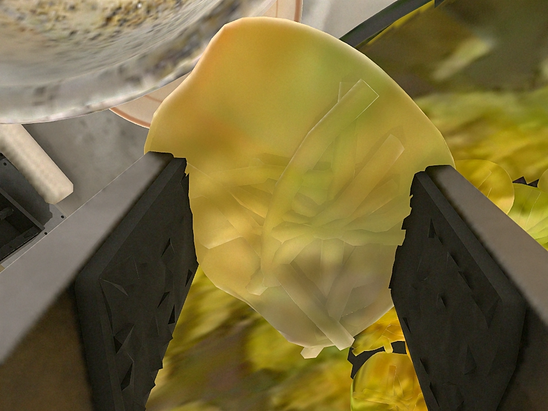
Which one is more in the foreground, the point at (393, 394) or the point at (403, 45)? Answer in a sentence.
The nearer to the camera, of the point at (393, 394) and the point at (403, 45), is the point at (403, 45).
In the actual world, the point at (279, 62) is how far from the point at (168, 162), in centimetres? Answer in a sentence.
The point at (279, 62) and the point at (168, 162) are 2.3 centimetres apart.
What's the straight distance from the point at (228, 31) over to the point at (28, 79), in centimetres? Answer in a sentence.
distance from the point at (228, 31) to the point at (28, 79) is roughly 8.5 centimetres
